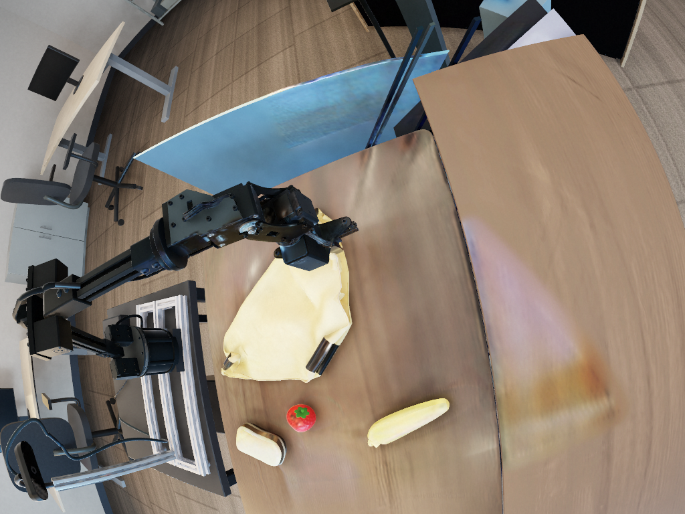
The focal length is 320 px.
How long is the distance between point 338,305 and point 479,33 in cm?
144.4

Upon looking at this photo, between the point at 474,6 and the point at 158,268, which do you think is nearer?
the point at 158,268

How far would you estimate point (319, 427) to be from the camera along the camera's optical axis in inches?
15.39

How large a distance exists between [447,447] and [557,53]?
1.486 ft

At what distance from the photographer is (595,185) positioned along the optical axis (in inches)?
7.97

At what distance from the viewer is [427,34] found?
236mm

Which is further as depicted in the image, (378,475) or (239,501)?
(239,501)

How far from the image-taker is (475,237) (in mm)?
246

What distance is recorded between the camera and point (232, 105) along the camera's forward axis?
1737mm

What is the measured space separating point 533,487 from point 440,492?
15.8 centimetres

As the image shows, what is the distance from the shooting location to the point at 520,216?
0.23 meters

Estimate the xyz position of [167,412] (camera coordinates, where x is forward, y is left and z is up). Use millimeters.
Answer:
(555, 378, -336)

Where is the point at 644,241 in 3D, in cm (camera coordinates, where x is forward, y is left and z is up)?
(17.7, -24.9, 1.2)

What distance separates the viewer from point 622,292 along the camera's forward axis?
7.20 inches

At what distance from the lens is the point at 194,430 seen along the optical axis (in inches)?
20.27

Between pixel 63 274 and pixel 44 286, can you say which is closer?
pixel 44 286

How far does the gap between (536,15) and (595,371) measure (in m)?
0.54
